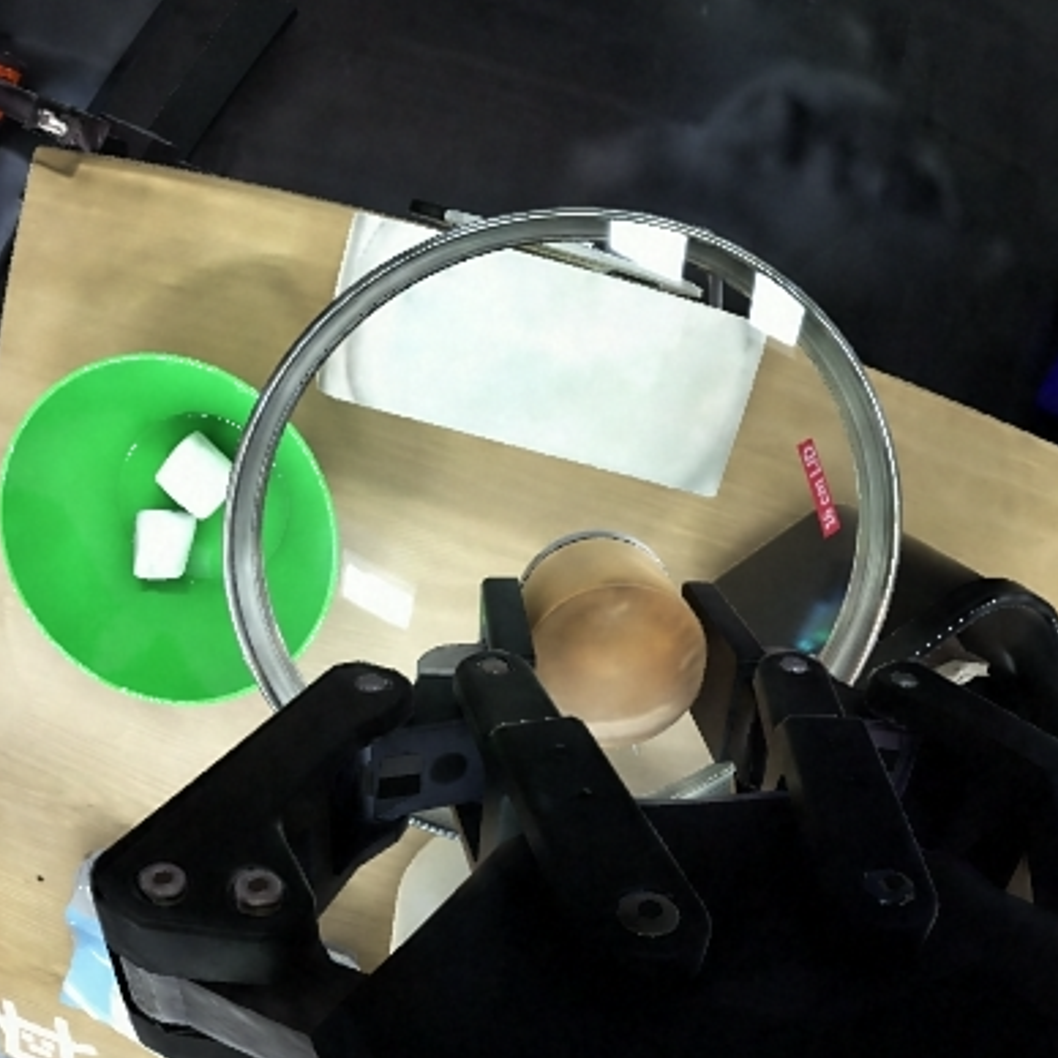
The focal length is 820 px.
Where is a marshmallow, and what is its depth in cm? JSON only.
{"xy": [159, 541], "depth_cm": 37.6}
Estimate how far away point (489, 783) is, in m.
0.100
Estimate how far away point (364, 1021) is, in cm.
6.1
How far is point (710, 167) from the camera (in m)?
1.021
